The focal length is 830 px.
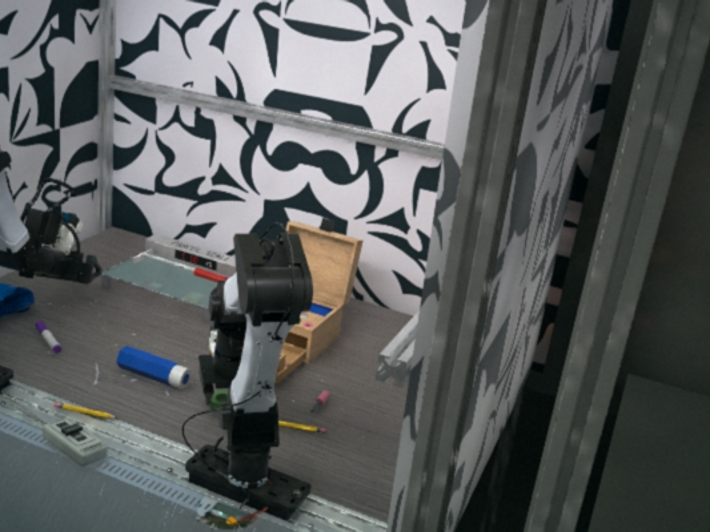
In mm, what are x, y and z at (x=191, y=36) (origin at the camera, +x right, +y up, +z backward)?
(-401, 563, -2035)

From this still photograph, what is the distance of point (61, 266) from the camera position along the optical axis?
5.660 ft

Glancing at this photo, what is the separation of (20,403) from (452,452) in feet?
3.111

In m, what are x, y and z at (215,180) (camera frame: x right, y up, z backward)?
(-0.359, 0.221, -2.135)

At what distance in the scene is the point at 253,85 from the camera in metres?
2.007

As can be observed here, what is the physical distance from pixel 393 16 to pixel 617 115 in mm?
1213

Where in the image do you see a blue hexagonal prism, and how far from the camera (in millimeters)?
(133,355), 1600 millimeters

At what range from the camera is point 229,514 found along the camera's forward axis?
1291 mm

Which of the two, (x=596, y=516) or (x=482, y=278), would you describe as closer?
(x=482, y=278)

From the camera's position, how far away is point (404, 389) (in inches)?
65.98

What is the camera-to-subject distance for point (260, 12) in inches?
76.44

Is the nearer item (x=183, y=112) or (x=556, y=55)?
(x=556, y=55)

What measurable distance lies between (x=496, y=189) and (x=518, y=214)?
49.3cm

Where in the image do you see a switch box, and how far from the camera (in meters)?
(59, 431), 1.367 meters

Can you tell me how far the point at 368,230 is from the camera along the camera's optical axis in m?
2.003

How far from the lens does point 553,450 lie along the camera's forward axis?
2.471 ft

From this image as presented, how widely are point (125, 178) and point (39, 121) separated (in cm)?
30.9

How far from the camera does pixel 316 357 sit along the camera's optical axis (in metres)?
1.752

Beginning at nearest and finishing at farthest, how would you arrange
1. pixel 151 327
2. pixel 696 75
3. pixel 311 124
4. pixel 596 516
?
pixel 696 75
pixel 596 516
pixel 151 327
pixel 311 124
